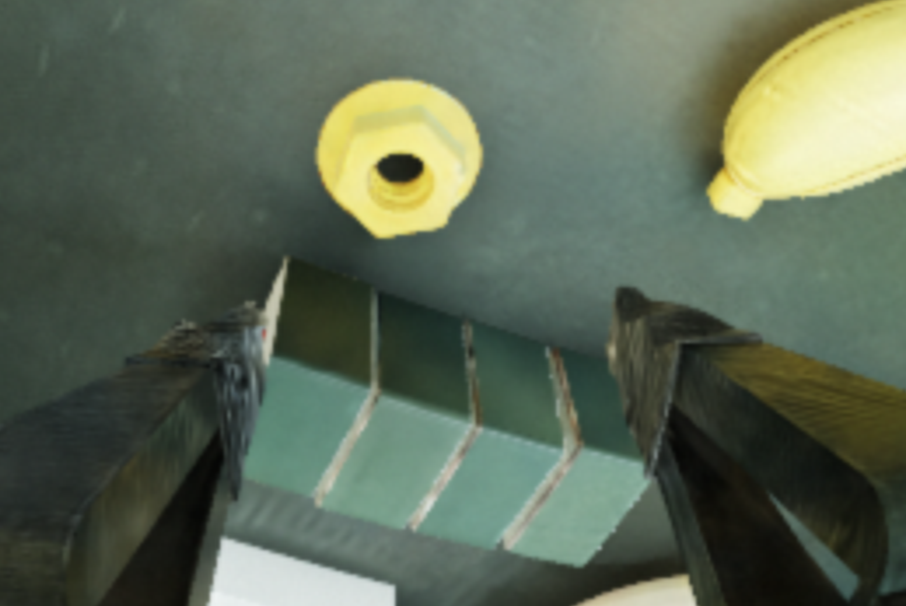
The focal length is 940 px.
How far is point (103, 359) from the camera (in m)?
0.228
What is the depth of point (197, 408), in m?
0.112
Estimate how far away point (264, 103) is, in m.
0.192
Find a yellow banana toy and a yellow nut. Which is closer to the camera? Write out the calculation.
Yellow banana toy: at (820, 99), depth ≈ 16.0 cm
Yellow nut: at (453, 131), depth ≈ 19.1 cm
Depths: 16.0 < 19.1
Answer: yellow banana toy
